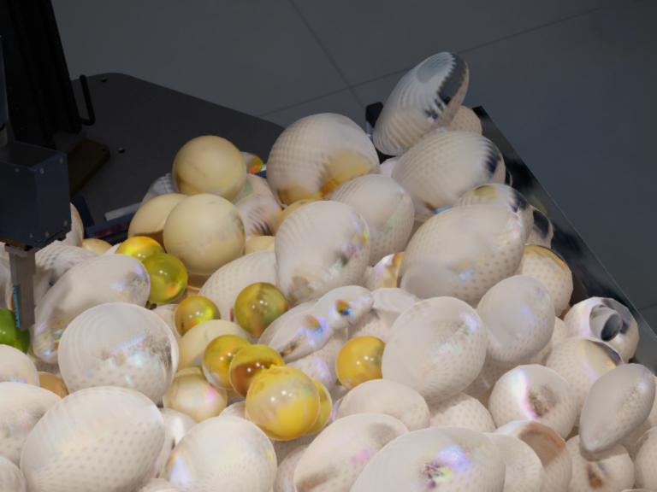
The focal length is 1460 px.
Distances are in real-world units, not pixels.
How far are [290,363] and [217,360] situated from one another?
0.065 metres

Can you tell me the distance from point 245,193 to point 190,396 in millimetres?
369

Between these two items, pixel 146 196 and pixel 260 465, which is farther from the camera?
pixel 146 196

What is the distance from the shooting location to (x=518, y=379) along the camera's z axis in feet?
4.260

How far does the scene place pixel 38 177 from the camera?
121.2 cm

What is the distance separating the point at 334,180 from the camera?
1585 millimetres

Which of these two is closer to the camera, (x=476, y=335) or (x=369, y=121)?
(x=476, y=335)

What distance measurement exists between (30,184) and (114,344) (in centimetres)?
15.1

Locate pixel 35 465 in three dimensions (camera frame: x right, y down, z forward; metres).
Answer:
(-0.221, 0.166, 1.101)

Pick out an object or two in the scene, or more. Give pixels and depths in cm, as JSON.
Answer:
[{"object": "bare pear", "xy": [190, 230], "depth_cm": 144.9}, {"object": "white foam sleeve", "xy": [399, 129], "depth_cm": 160.9}, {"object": "wrapped fruit", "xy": [87, 424], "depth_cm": 110.3}, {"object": "mandarin", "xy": [277, 395], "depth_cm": 119.7}]

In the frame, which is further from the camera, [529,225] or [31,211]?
[529,225]

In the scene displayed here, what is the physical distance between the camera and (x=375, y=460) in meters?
1.109

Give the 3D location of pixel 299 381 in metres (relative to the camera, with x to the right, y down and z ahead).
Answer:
(-0.024, 0.112, 1.208)

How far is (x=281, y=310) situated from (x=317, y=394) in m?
0.168

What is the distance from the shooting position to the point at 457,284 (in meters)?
1.394

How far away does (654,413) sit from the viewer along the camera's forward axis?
1383 millimetres

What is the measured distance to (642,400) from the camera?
1.283 meters

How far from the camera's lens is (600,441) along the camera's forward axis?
1.266 m
